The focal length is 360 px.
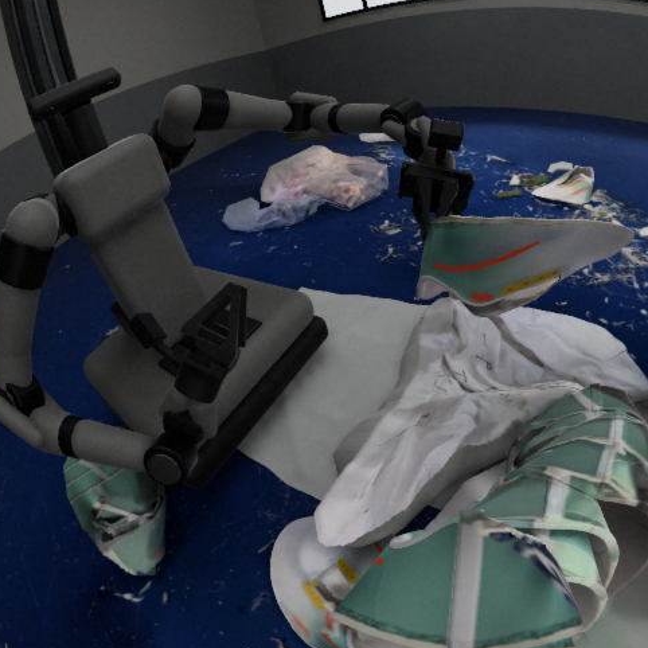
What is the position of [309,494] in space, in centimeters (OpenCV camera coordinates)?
(-3.1, 32.9, 65.1)

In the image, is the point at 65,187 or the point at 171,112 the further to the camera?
the point at 171,112

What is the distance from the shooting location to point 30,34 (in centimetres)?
34.7

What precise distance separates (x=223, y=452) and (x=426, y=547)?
0.529 meters

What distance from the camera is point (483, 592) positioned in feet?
0.579

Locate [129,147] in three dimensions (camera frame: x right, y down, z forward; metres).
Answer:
(-0.335, -0.287, 0.500)

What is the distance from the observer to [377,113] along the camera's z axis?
53.9cm

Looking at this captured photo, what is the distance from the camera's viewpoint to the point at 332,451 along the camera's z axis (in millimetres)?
711

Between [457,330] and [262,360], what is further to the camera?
[457,330]

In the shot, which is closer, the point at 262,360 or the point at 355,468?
the point at 355,468

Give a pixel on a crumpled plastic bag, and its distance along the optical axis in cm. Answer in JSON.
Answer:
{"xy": [320, 163], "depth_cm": 157.8}

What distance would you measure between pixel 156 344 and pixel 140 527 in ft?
1.365

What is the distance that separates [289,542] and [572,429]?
0.498 metres

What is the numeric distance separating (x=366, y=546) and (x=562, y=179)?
1557 millimetres

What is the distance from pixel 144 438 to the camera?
43.8 centimetres

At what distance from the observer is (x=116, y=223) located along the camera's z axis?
1.729ft

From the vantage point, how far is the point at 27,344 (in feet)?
1.356

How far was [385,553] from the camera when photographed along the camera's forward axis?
0.240 metres
